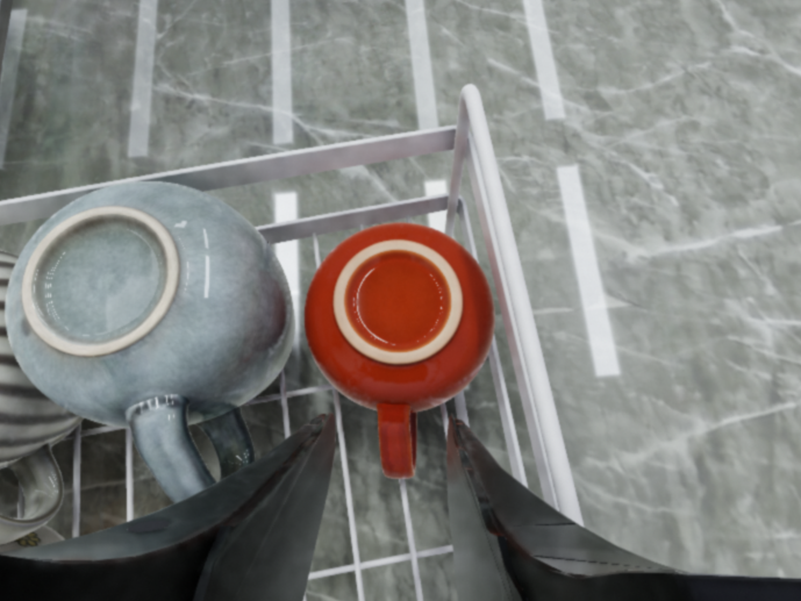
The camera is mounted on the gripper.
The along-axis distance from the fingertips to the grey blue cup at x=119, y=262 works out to 4.1 cm.
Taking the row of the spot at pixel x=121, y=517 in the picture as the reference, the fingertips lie above it.
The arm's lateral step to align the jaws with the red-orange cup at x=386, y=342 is 0.4 cm to the left.
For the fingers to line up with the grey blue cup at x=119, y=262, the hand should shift 9.5 cm to the left.
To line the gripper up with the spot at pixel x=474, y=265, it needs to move 3.1 cm to the right.
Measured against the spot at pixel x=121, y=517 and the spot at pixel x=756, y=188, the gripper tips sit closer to the spot at pixel x=121, y=517.
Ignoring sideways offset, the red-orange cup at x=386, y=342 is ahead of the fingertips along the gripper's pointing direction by 3.6 cm.
